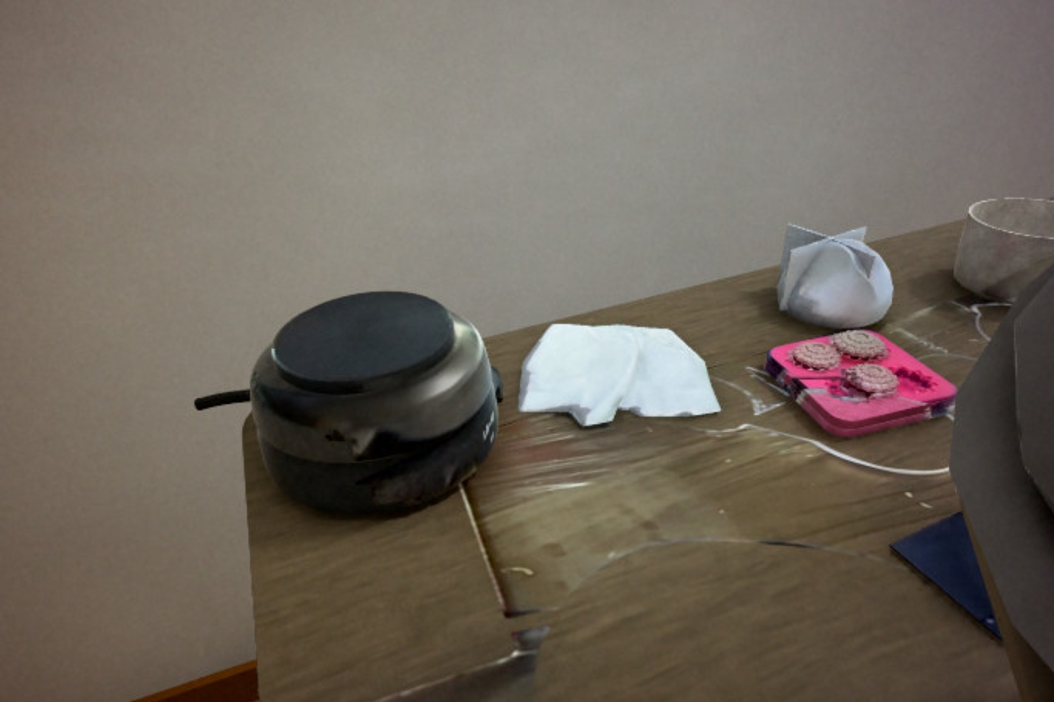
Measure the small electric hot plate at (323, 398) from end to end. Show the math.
Real size ≈ 14.5 cm
Opposite edges: (276, 484), (469, 322)
Size in pixels = √((469 − 276)² + (484 − 322)²) = 252 px
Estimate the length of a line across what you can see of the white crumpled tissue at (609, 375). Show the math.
Real size ≈ 12.6 cm
Opposite edges: (521, 373), (709, 378)
Size in pixels = √((709 − 521)² + (378 − 373)²) = 188 px
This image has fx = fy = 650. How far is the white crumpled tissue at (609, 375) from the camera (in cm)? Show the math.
Depth = focal length × real size / size in pixels = 650 × 12.6 / 188 = 43.6 cm
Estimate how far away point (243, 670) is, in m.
1.012
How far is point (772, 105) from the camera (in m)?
0.835
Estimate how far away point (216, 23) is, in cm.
59.9
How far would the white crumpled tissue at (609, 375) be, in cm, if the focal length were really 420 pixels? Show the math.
Depth = focal length × real size / size in pixels = 420 × 12.6 / 188 = 28.1 cm
